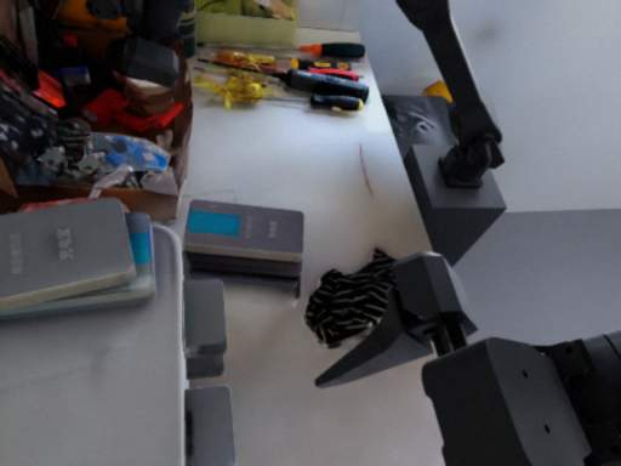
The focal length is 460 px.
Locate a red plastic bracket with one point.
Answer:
(101,109)

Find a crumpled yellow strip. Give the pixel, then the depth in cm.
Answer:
(257,85), 78.7 cm

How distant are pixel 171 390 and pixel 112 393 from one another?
3.8cm

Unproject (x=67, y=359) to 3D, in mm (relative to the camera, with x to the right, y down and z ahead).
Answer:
(-165, 86, 311)

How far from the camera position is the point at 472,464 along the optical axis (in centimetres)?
16.1

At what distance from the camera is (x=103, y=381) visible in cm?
30.8

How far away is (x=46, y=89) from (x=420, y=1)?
0.500m

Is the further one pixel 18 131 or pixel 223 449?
pixel 18 131

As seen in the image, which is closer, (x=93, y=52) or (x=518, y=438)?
(x=518, y=438)

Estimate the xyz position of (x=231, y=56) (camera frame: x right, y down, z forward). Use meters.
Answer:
(-0.144, -0.319, 0.829)

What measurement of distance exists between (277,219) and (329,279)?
11.8 centimetres

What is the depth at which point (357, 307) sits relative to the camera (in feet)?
1.977

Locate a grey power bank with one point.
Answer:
[74,254]

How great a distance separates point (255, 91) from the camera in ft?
2.579

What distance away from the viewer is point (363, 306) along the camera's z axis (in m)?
0.605

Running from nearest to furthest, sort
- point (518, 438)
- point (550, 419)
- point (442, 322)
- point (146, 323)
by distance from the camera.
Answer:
point (518, 438), point (550, 419), point (442, 322), point (146, 323)

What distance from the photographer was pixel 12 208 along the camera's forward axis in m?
0.561

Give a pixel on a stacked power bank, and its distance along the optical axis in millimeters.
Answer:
(248,280), 598 millimeters

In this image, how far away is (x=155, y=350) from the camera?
1.069ft

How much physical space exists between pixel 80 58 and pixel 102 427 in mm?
627

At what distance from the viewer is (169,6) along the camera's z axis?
549 millimetres

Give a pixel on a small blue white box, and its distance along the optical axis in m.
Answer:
(73,78), 0.689 m
